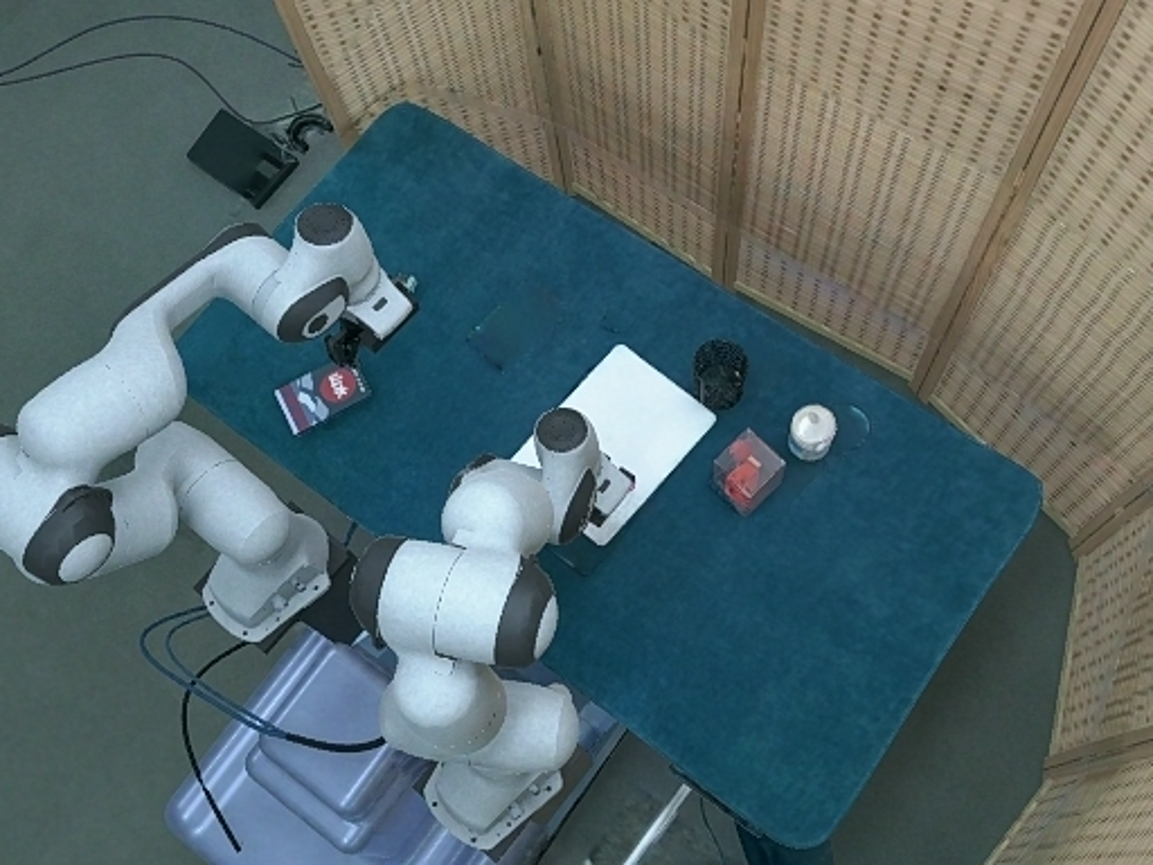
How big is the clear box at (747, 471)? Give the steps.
Physical size ≈ 10.9 cm
Endpoints: (725, 494), (771, 448)
Apparent size = √((771 − 725)² + (494 − 448)²) = 65 px
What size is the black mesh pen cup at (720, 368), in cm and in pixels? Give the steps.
Physical size ≈ 11.5 cm
Endpoints: (720, 340), (720, 409)
Apparent size = 409 − 340 = 69 px
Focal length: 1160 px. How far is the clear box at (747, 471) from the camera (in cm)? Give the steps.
Distance from the camera = focal length × physical size / apparent size = 1160 × 10.9 / 65 = 194.5 cm
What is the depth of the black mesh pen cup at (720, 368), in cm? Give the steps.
Distance from the camera = focal length × physical size / apparent size = 1160 × 11.5 / 69 = 193.3 cm
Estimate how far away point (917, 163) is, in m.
2.030
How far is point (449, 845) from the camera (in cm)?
209.3
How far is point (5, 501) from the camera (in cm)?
126.0
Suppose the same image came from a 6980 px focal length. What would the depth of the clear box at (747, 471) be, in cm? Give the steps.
Distance from the camera = focal length × physical size / apparent size = 6980 × 10.9 / 65 = 1170.5 cm
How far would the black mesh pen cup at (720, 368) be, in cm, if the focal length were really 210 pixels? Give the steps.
Distance from the camera = focal length × physical size / apparent size = 210 × 11.5 / 69 = 35.0 cm
